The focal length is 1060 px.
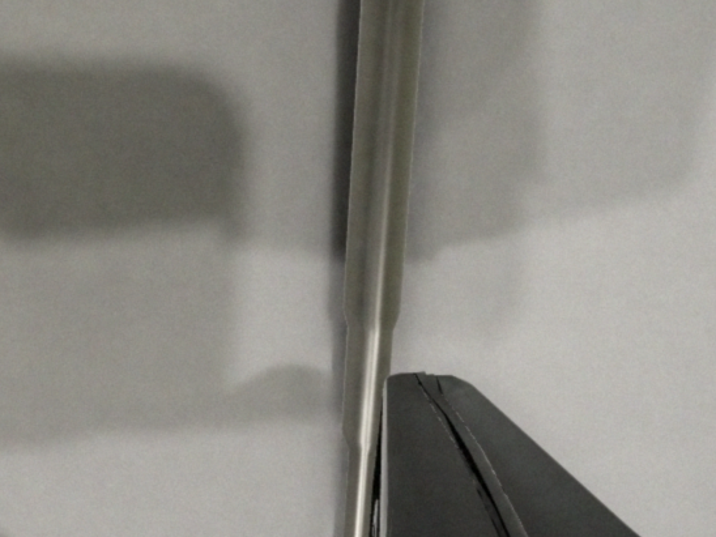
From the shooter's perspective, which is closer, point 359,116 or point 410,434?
point 410,434

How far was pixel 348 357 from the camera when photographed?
0.367ft

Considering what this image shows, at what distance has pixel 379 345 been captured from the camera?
0.11 m

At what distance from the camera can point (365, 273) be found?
10.7 cm

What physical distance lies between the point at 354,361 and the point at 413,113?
26 mm

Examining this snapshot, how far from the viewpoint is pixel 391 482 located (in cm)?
7.1

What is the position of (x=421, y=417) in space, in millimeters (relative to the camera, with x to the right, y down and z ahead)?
(5, 11, 82)

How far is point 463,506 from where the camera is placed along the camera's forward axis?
0.07m

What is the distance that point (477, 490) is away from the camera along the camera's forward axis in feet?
0.23

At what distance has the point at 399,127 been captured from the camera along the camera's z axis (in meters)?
0.10

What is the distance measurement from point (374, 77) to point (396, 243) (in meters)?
0.02

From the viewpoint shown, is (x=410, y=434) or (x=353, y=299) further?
(x=353, y=299)

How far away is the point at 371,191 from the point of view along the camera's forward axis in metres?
0.10

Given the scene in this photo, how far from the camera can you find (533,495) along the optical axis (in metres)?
0.07

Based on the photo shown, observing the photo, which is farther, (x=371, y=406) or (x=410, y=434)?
(x=371, y=406)

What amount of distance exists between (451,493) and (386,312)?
0.133 feet

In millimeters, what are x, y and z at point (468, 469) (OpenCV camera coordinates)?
(7, 14, 74)

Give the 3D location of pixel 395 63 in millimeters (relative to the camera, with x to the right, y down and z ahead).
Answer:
(3, -19, 100)
